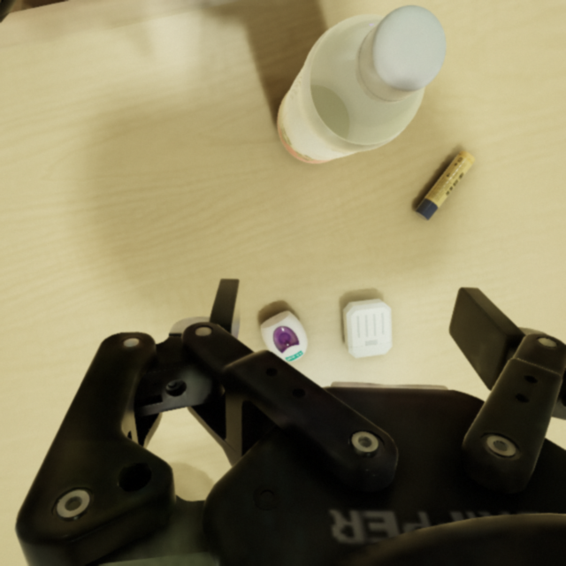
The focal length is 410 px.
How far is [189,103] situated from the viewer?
344 mm

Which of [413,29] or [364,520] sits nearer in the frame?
[364,520]

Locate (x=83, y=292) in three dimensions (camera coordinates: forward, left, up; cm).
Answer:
(37.1, 18.3, -0.9)

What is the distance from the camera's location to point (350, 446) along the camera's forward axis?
7.4 cm

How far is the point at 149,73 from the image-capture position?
0.336 metres

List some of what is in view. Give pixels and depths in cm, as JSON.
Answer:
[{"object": "bottle", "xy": [343, 126], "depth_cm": 20.4}, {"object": "small white container", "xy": [294, 344], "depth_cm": 38.3}, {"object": "yellow lip balm", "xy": [441, 188], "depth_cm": 36.9}, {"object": "white earbud case", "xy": [365, 341], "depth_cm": 38.9}]

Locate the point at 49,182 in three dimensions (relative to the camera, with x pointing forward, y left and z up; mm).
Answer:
(347, 199, 86)

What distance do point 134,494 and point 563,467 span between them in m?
0.081

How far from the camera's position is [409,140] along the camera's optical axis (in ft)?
1.218

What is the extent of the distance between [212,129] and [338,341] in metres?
0.233

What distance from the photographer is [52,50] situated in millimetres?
324

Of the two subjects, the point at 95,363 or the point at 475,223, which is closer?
the point at 95,363

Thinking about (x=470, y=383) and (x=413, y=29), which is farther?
(x=470, y=383)

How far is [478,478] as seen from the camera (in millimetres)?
74

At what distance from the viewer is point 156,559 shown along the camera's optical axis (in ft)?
0.221

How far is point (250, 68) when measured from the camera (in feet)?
1.126

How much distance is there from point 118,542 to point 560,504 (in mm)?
77

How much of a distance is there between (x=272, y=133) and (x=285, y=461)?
325 millimetres
